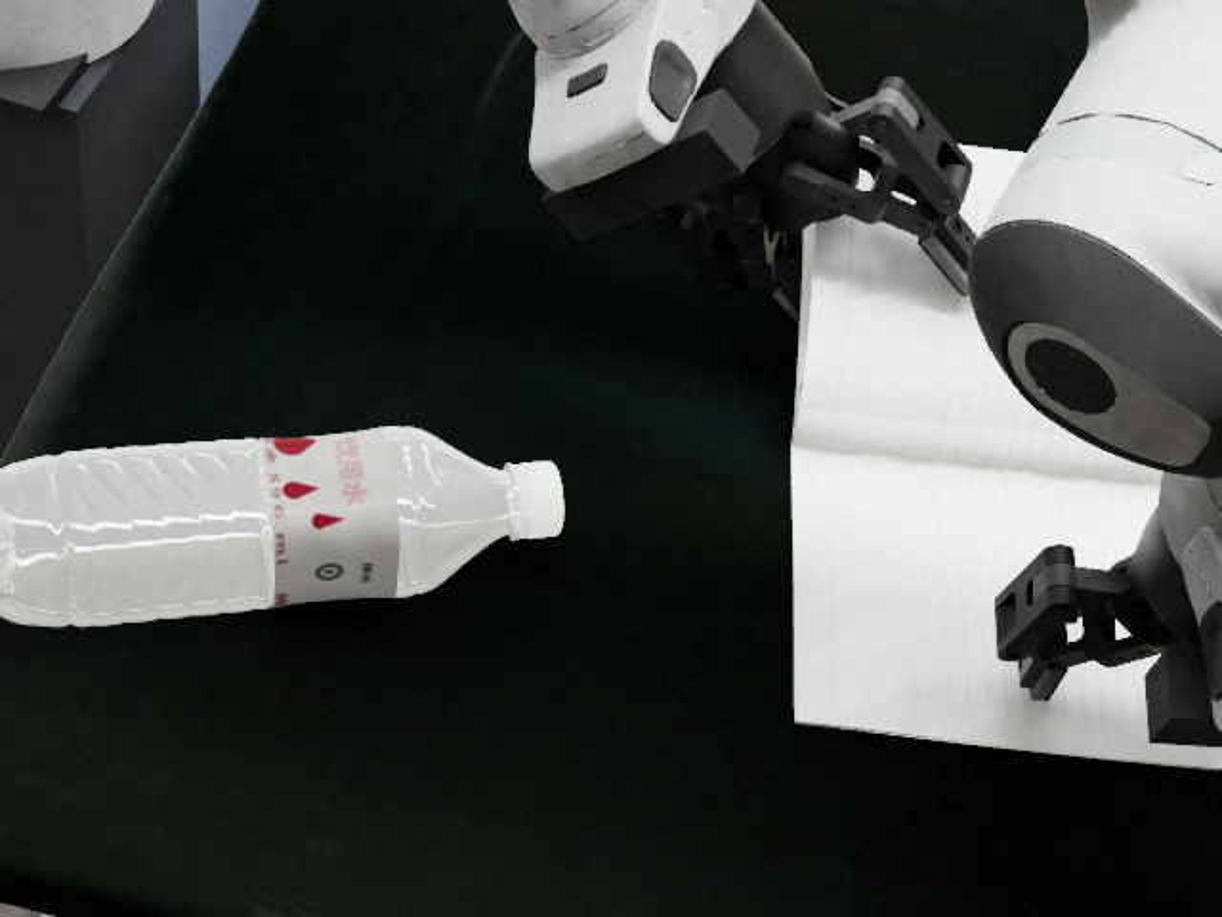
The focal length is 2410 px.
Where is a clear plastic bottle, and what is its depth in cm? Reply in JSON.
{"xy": [438, 512], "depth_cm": 95.3}
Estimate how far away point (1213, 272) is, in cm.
71.8
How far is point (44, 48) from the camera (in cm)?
117.8
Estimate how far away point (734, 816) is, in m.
0.936
